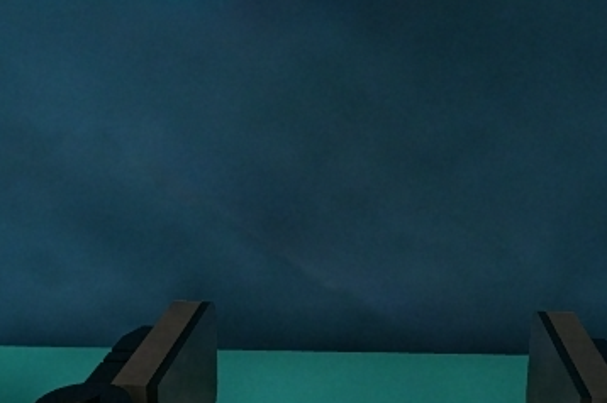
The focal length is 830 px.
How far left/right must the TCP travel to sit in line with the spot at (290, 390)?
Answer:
left: 0.7 inches
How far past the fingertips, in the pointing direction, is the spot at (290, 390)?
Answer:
0.6 inches
